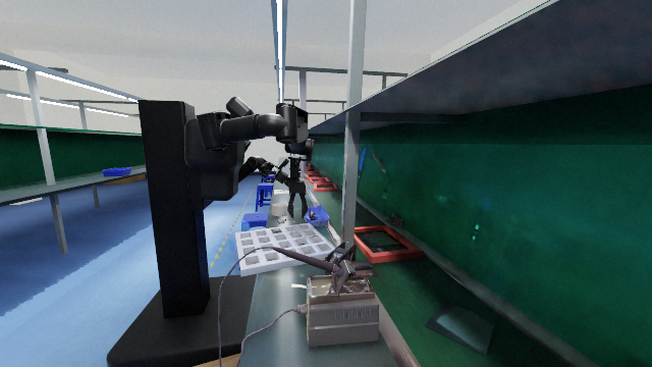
Tell me how far into the scene the soldering iron stand at (x=360, y=289) sits, measured from the camera. Give it in m.
0.552
Is the grey metal post at (x=349, y=207) less than 0.5 meters out from the lens? (yes/no)
no
what's the real distance the soldering station at (x=363, y=315) to the soldering iron stand at (x=360, y=289)
Give it in m.
0.059
Check whether the surface at (x=148, y=284) lies at a greater depth than the dark thin sheet at (x=460, y=331). (yes/no)
yes
Please report the distance between the lens and the soldering station at (x=363, y=315). Give it in m.
0.504
In this picture, how far from the camera is the surface at (x=272, y=216)? Give it in m.
1.392
Estimate how far from the lens the surface at (x=471, y=137) is. Give it in m.
0.826
Find the distance between the dark thin sheet at (x=460, y=331) and the grey metal post at (x=349, y=207). Give it in m.
0.465
